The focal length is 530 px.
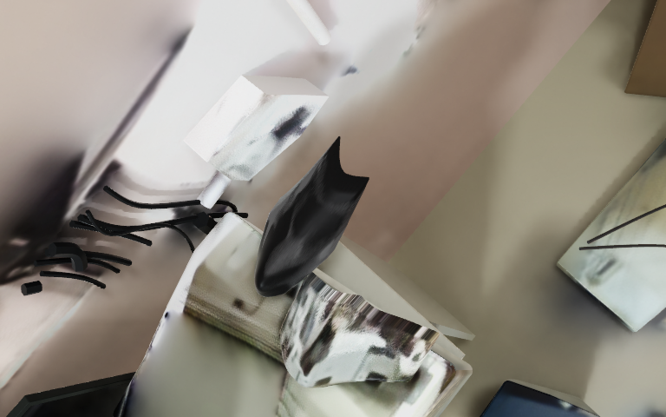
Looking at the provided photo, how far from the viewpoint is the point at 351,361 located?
623 millimetres

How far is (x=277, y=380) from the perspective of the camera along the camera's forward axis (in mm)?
664

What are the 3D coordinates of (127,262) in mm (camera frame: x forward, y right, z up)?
(752, -293, -77)

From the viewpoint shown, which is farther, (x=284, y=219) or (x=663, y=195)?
(x=663, y=195)

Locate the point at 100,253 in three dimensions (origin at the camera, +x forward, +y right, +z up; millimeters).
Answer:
(709, -313, -60)

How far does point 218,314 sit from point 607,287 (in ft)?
3.745

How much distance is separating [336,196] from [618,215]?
1108mm

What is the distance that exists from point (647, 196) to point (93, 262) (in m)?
1.394

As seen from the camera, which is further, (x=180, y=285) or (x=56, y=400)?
(x=180, y=285)

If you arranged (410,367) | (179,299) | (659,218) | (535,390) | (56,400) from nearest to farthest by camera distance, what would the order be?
(410,367) → (56,400) → (179,299) → (535,390) → (659,218)

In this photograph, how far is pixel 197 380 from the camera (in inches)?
27.64

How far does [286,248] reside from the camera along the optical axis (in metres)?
0.662

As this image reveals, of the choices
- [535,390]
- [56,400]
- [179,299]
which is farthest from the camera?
[535,390]

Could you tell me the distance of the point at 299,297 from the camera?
0.668m

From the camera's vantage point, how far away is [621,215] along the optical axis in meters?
1.453

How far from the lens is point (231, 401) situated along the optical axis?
0.678 meters

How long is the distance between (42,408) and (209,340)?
208 mm

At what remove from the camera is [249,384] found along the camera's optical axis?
67.5 cm

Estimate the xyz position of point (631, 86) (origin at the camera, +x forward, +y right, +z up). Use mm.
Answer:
(1538, 871, 355)

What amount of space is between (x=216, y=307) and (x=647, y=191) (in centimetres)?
126.5

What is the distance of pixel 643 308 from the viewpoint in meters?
1.379

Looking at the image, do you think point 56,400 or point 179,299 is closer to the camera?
point 56,400

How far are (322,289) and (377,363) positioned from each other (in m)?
0.112
